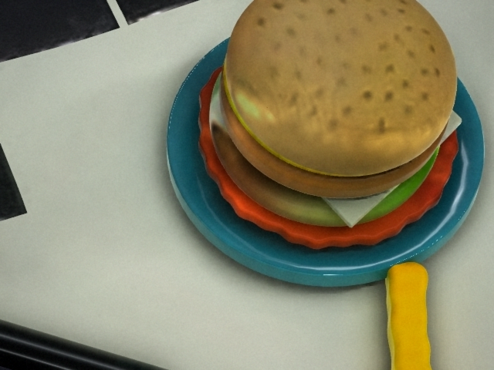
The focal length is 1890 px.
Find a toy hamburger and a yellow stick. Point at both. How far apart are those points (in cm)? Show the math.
Toy hamburger: at (360, 98), depth ≈ 52.9 cm
Yellow stick: at (404, 355), depth ≈ 54.7 cm
Gap across the image ≈ 7.5 cm
Depth gap = 54.7 - 52.9 = 1.8 cm
Distance = √(gap across the image² + depth gap²) = √(7.5² + 1.8²) = 7.7 cm
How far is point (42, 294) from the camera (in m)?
0.570
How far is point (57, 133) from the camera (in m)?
0.602
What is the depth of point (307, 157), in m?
0.533
